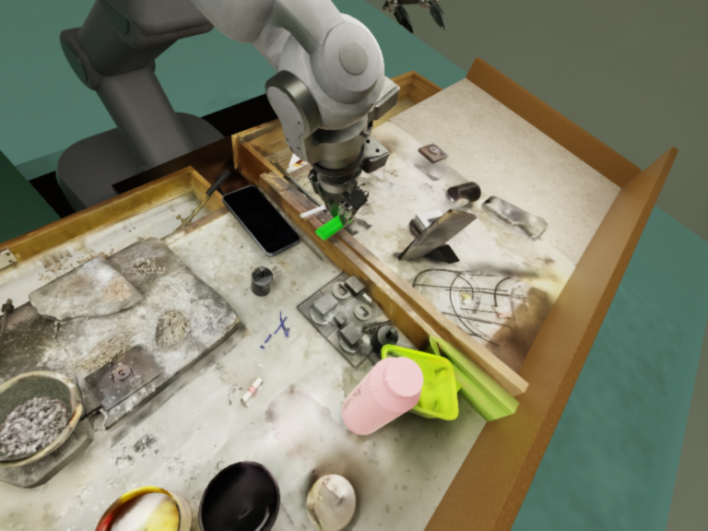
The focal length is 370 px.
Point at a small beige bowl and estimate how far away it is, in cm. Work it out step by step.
Pixel: (329, 503)
Edges: (306, 502), (355, 502)
Size in pixels = 355 - 306 = 49 px
True size ≈ 6.4 cm
Depth = focal length * true size / size in pixels = 370 * 6.4 / 49 = 48.3 cm
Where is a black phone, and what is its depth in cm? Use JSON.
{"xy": [271, 241], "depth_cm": 65.5}
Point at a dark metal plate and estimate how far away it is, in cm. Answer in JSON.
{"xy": [145, 369], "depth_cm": 47.5}
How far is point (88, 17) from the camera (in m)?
0.88
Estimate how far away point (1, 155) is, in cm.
99.1
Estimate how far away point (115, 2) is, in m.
0.70
